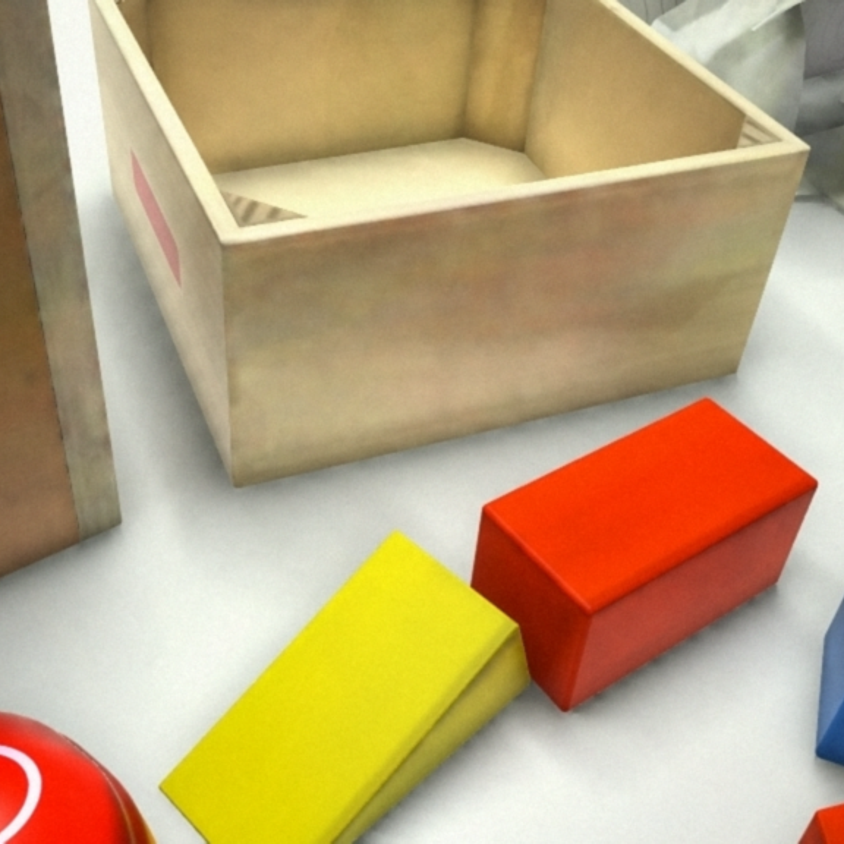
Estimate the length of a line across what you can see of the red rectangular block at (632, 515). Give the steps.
Actual size: about 4.1 cm
Edge pixels: (593, 451), (701, 628)
Size in pixels = sqrt((701 - 593)^2 + (628 - 451)^2) = 207 px
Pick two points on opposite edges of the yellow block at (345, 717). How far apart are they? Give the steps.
Actual size: about 3.2 cm
Edge pixels: (278, 655), (417, 783)
Size in pixels = sqrt((417 - 278)^2 + (783 - 655)^2) = 189 px
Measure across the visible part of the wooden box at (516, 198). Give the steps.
Actual size: about 15.6 cm
Edge pixels: (135, 247), (807, 161)
Size in pixels = sqrt((807 - 135)^2 + (247 - 161)^2) = 677 px
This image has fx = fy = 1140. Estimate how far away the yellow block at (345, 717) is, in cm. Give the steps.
Distance = focal length * actual size / size in pixels = 1140 * 3.2 / 189 = 19.3 cm
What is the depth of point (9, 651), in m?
0.21
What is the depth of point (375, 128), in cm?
35.0
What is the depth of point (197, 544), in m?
0.24
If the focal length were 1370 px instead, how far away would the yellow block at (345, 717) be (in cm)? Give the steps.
Distance = focal length * actual size / size in pixels = 1370 * 3.2 / 189 = 23.2 cm
